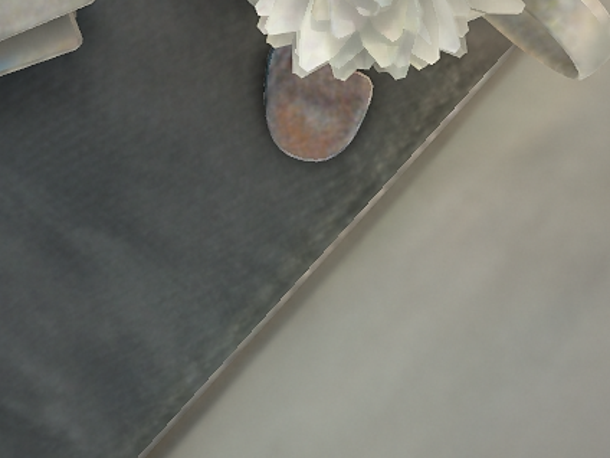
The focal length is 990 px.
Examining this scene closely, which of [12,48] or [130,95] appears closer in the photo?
[12,48]

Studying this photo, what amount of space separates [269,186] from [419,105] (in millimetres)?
89

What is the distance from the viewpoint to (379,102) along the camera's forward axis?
0.511 m

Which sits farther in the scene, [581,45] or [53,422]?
[53,422]

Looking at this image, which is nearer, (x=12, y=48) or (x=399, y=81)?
(x=12, y=48)

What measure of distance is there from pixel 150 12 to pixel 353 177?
13.3 cm

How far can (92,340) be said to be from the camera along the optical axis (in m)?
0.525

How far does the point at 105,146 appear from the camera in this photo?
501 millimetres

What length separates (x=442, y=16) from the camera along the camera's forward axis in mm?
221

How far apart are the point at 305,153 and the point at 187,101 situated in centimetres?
6.5

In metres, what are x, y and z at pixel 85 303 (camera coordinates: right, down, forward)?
(-0.113, 0.038, 0.519)

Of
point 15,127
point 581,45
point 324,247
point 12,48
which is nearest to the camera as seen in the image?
point 581,45

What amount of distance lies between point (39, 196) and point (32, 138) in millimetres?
29

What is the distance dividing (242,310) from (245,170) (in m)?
0.076

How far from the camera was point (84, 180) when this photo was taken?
0.504m

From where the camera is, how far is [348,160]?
1.695ft

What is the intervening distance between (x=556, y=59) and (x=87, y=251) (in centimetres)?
27.2

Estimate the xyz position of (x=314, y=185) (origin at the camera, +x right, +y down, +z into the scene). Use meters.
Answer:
(0.005, -0.023, 0.518)

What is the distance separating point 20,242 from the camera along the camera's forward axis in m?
0.508

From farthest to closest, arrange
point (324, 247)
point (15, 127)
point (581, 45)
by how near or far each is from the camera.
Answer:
point (324, 247), point (15, 127), point (581, 45)

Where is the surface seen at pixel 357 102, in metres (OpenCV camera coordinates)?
(0.027, -0.065, 0.504)

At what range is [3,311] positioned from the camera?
0.516m

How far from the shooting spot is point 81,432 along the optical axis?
53.7 cm
